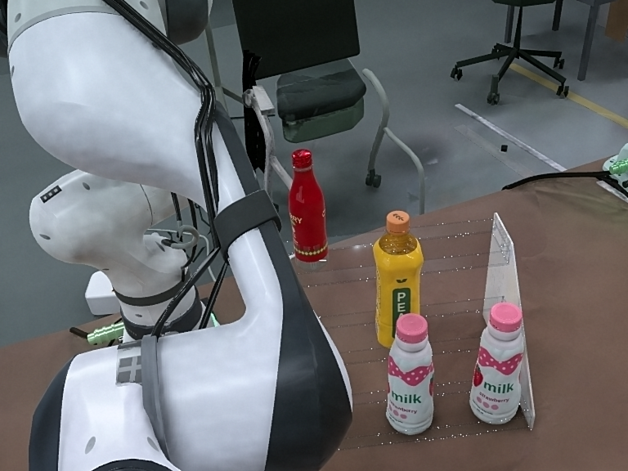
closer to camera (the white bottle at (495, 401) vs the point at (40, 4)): point at (40, 4)
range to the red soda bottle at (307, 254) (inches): 37
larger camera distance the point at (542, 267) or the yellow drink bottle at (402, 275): point at (542, 267)
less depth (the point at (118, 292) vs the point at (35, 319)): point at (118, 292)
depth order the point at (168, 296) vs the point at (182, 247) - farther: point at (168, 296)
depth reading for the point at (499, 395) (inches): 35
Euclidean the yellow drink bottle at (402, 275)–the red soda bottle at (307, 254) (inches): 6
